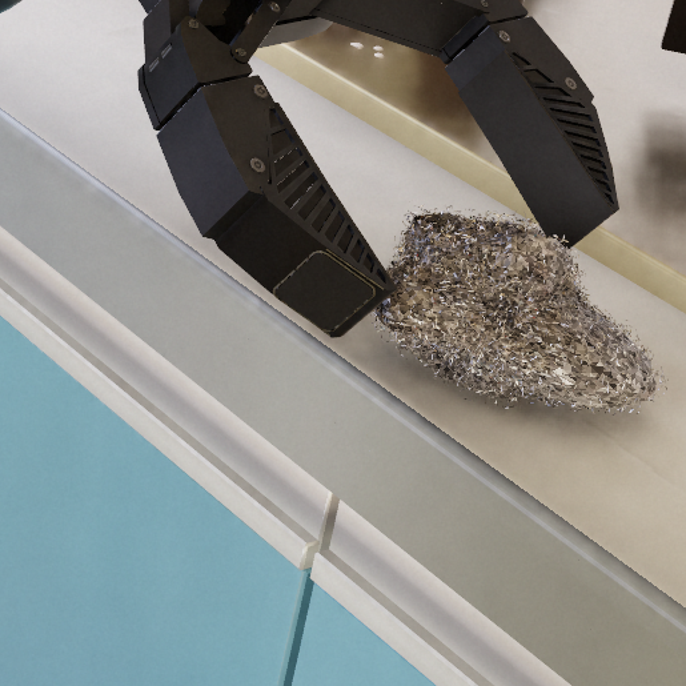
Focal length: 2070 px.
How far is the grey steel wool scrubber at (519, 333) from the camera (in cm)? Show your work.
Real size ~ 5.1 cm
Opposite edges: (499, 398), (551, 235)
Size in pixels = sqrt((551 - 499)**2 + (398 - 235)**2) = 171 px
Depth = focal length * real size / size in pixels = 2070 * 5.1 / 171 = 61.7 cm
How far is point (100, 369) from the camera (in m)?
0.782
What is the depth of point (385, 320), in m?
0.586
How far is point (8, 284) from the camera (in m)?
0.833
